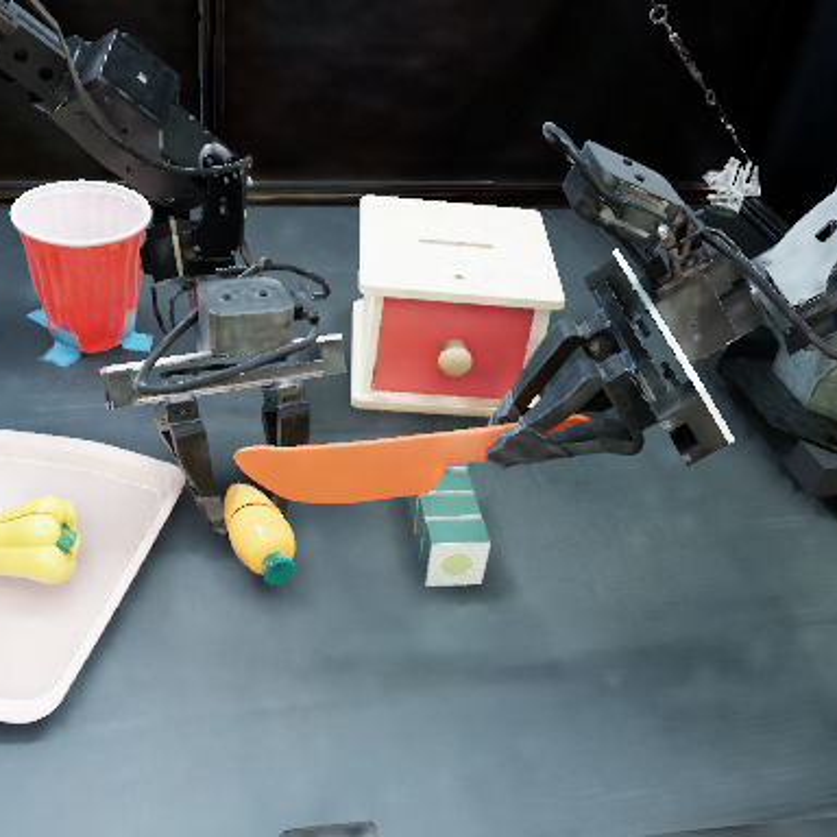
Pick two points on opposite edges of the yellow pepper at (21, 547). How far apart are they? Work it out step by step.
Real size ≈ 3.5 cm
Edge pixels: (21, 517), (21, 577)
Size in pixels = 577 - 517 = 60 px
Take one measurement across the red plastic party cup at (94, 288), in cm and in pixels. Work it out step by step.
Real size ≈ 13.5 cm
Edge pixels: (75, 181), (105, 350)
Size in pixels = √((105 - 75)² + (350 - 181)²) = 172 px
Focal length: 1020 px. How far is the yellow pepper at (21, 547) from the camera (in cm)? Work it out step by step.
Depth = focal length · real size / size in pixels = 1020 · 3.5 / 60 = 59.5 cm
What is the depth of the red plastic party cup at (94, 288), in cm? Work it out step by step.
Depth = focal length · real size / size in pixels = 1020 · 13.5 / 172 = 80.1 cm
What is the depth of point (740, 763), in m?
0.569
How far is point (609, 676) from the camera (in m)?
0.609
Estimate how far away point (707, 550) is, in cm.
70.8
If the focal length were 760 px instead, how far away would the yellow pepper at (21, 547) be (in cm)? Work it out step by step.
Depth = focal length · real size / size in pixels = 760 · 3.5 / 60 = 44.3 cm
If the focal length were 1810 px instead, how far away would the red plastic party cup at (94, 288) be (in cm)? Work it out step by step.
Depth = focal length · real size / size in pixels = 1810 · 13.5 / 172 = 142.1 cm
